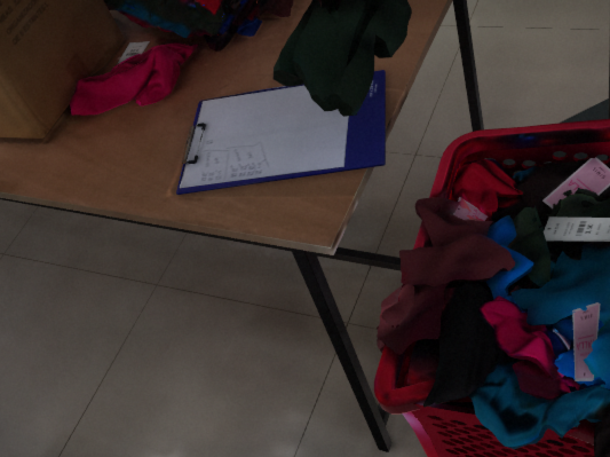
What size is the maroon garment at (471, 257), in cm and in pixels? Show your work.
Actual size ≈ 13.8 cm
Edges: (400, 266), (510, 253)
Size in pixels = √((510 - 400)² + (266 - 253)²) = 111 px
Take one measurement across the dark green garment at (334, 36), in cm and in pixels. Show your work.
Actual size ≈ 12.8 cm
Edges: (302, 16), (374, 61)
Size in pixels = √((374 - 302)² + (61 - 16)²) = 85 px
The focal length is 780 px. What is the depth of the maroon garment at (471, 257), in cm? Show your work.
Distance = focal length · actual size / size in pixels = 780 · 13.8 / 111 = 97.0 cm
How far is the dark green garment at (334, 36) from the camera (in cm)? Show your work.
Distance = focal length · actual size / size in pixels = 780 · 12.8 / 85 = 117.5 cm
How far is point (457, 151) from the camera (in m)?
1.100
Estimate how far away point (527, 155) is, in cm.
110.9
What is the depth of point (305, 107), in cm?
135.1
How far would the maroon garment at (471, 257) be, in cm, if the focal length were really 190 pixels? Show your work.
Distance = focal length · actual size / size in pixels = 190 · 13.8 / 111 = 23.6 cm
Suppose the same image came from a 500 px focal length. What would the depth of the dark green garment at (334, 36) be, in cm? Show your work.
Distance = focal length · actual size / size in pixels = 500 · 12.8 / 85 = 75.3 cm
